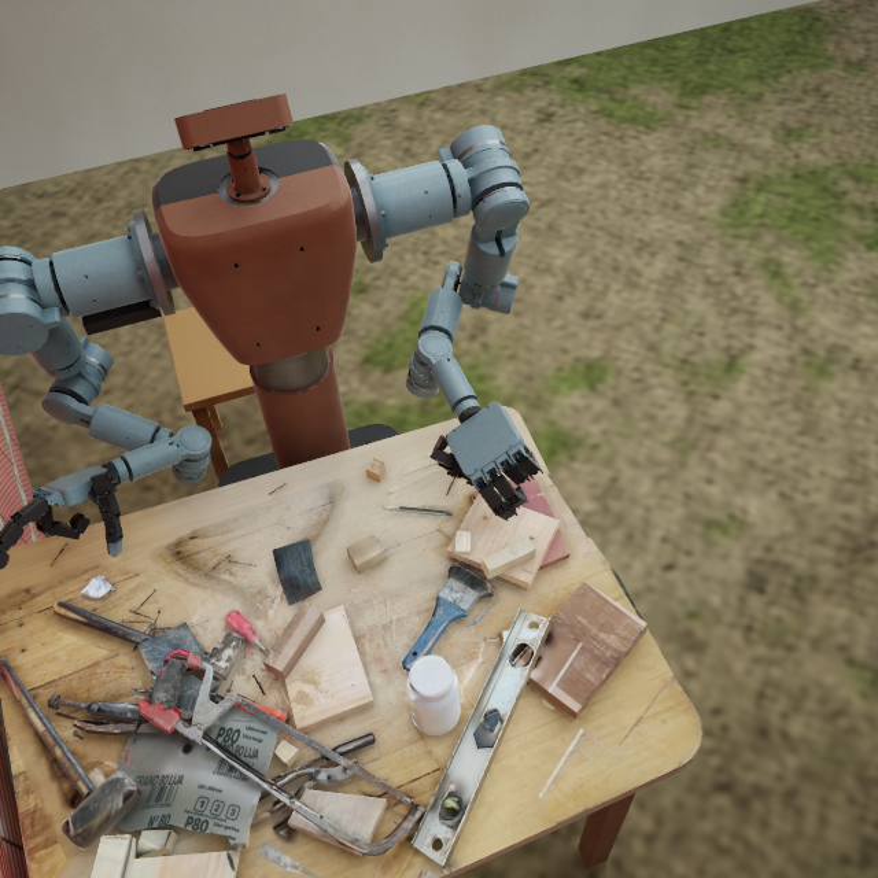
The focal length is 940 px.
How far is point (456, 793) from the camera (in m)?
1.348
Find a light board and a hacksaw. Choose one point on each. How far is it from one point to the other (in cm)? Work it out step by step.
Light board: at (331, 659), depth ~ 149.3 cm
Hacksaw: at (206, 711), depth ~ 142.1 cm
Difference across the image ~ 19.0 cm
Depth difference = 149.3 - 142.1 = 7.2 cm
Straight-line distance = sqrt(difference across the image**2 + depth difference**2) = sqrt(19.0**2 + 7.2**2) = 20.3 cm
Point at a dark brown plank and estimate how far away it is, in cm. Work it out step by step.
Pixel: (593, 657)
Edges: (543, 694), (617, 602)
Apparent size = sqrt((617 - 543)**2 + (694 - 602)**2) = 118 px
Real size ~ 19.3 cm
Depth = focal length * real size / apparent size = 940 * 19.3 / 118 = 153.7 cm
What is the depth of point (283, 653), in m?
1.466
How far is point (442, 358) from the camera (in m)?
1.594
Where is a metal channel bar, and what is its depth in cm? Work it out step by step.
Pixel: (497, 693)
Edges: (463, 728), (500, 744)
Apparent size = sqrt((500 - 463)**2 + (744 - 728)**2) = 40 px
Real size ~ 6.2 cm
Depth = focal length * real size / apparent size = 940 * 6.2 / 40 = 145.7 cm
